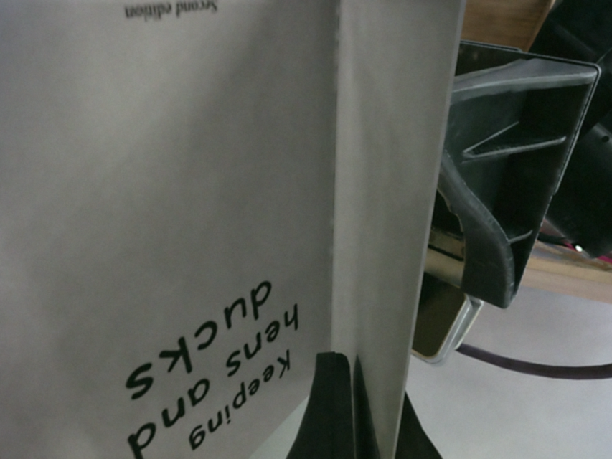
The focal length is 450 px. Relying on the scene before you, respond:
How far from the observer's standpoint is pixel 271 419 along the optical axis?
0.20 metres

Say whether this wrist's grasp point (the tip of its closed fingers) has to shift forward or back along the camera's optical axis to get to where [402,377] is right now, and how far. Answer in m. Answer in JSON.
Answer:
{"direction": "back", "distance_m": 0.049}

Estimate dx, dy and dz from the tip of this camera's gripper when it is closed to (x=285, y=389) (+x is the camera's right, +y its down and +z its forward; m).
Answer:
(-0.017, 0.033, 0.101)

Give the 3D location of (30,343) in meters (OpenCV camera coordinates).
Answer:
(-0.059, 0.024, 0.098)

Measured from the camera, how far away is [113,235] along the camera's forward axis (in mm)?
106

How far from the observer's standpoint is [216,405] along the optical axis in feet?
0.53

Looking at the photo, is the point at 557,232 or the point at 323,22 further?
the point at 557,232

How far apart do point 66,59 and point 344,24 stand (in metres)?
0.07

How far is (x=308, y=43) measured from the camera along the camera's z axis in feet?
0.45

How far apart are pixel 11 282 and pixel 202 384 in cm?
7.6

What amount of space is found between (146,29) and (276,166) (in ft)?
0.19

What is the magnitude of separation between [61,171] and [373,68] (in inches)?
2.56

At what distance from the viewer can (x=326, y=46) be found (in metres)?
0.14

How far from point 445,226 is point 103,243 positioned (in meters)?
0.16

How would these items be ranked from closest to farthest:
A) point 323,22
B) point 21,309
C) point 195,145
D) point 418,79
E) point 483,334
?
point 418,79 → point 21,309 → point 195,145 → point 323,22 → point 483,334

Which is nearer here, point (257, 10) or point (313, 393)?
point (313, 393)

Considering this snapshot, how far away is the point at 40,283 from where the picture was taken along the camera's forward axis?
0.10 m

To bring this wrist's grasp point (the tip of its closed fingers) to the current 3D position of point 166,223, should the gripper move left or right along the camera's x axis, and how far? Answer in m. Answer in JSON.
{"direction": "left", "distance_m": 0.044}

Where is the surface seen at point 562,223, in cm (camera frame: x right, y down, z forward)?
(14.2, -0.3, 25.0)

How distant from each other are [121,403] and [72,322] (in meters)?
0.03

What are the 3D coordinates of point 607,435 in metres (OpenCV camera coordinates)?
(0.413, 0.283, 0.615)

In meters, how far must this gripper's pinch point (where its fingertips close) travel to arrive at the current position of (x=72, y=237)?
0.07

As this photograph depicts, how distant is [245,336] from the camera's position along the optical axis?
161 mm

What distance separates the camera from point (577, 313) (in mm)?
764

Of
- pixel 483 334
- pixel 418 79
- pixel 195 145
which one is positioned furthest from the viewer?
pixel 483 334

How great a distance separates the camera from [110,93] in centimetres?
9.4
